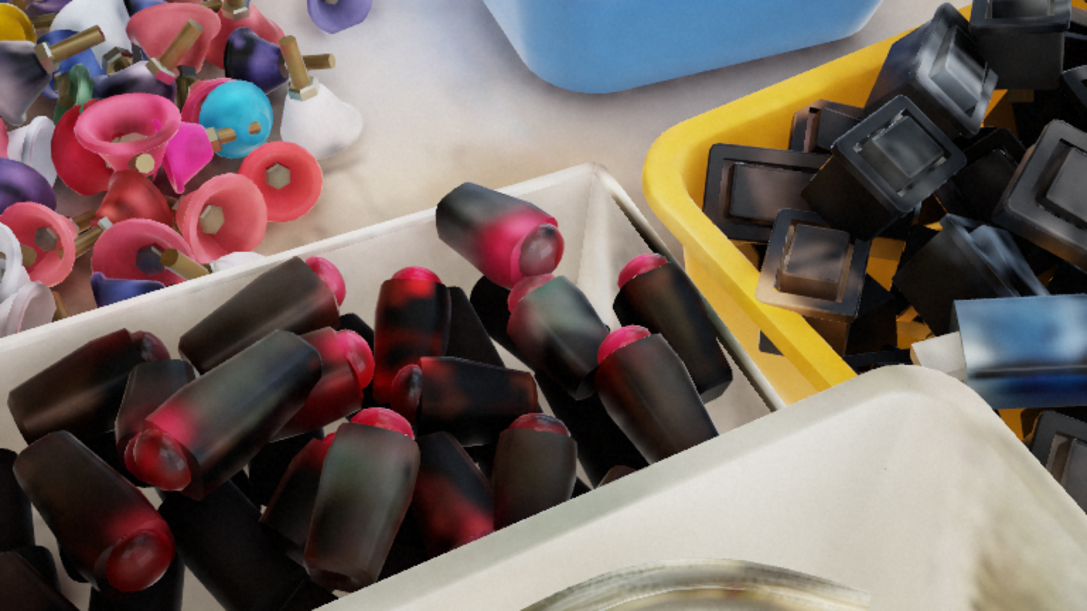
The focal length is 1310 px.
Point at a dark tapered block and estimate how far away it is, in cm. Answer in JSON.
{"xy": [341, 536], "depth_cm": 23.3}
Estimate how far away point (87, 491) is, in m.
0.243
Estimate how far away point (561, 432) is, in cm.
26.0
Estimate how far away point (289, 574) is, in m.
0.253
